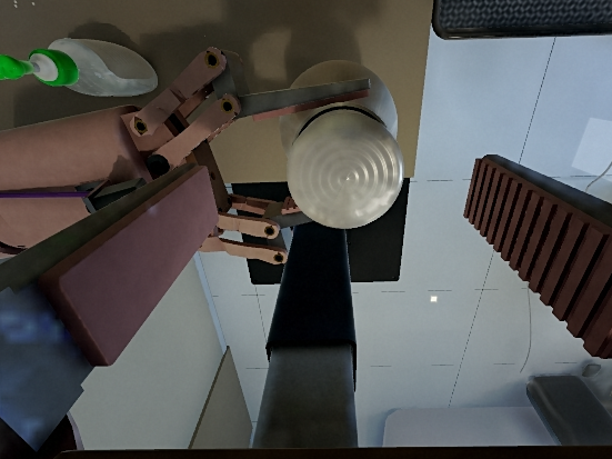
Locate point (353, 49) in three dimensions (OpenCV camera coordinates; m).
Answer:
(0.063, -0.225, 0.363)

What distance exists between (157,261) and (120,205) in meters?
0.014

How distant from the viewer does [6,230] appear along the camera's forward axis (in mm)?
173

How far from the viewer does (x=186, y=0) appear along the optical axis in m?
0.358

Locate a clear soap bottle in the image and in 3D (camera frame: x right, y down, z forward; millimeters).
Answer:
(114,72), at (-193, -161, 319)

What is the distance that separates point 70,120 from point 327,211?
0.436 ft

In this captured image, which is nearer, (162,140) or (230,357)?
(162,140)

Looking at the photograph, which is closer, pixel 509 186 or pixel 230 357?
pixel 509 186

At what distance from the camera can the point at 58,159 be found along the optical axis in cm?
15.0

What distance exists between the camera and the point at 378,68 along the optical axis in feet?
1.214

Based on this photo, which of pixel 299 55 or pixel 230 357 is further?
pixel 230 357

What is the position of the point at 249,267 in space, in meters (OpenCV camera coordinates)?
(-0.200, 0.142, 1.097)

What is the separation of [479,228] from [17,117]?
0.596 meters

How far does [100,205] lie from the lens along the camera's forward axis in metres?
0.124

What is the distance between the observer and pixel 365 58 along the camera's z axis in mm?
366

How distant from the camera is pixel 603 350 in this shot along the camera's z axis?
4.4cm

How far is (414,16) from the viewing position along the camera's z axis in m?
0.341

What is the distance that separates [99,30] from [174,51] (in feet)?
0.294
